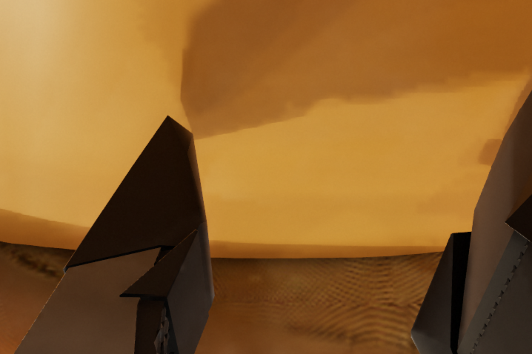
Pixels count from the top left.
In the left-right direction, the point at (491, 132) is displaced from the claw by 2.7 centimeters to the right.
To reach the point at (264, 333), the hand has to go left.
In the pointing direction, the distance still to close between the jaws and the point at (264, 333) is 2.1 centimeters.
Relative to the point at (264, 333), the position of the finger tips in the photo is higher.
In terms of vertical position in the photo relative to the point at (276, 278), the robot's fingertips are further up.
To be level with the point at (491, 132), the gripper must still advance 0.6 centimeters.
